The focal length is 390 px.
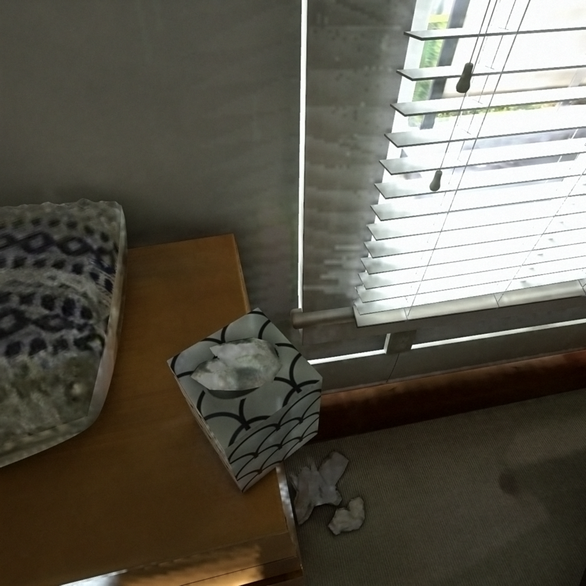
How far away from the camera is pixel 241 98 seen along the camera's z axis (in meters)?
0.568

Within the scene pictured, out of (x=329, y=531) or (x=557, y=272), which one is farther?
(x=329, y=531)

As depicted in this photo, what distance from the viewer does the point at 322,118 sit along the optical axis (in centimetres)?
56.6

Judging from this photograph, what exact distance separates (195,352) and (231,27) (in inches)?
16.31

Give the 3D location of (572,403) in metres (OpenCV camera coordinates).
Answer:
(0.929, 0.366, 1.299)

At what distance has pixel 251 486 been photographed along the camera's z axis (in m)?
0.431

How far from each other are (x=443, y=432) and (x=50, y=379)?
1.177 meters

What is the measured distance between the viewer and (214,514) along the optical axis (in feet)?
1.356

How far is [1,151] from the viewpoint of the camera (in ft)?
1.899

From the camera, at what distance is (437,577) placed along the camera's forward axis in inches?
39.69

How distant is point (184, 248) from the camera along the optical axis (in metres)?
0.684

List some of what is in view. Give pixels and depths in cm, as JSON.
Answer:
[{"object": "blind slat", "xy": [577, 144], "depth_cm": 63.8}, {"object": "smaller crumpled tissue", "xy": [350, 520], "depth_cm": 108.3}, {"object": "patterned tissue box", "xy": [243, 432], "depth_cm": 33.2}]

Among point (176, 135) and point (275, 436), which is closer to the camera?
point (275, 436)

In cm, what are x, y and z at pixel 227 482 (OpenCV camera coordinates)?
(-7.3, 21.1, 43.4)

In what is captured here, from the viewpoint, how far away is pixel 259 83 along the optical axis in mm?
556

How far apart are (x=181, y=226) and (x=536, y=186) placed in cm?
66.0

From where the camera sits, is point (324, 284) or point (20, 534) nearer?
point (20, 534)

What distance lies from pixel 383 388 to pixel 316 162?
3.188ft
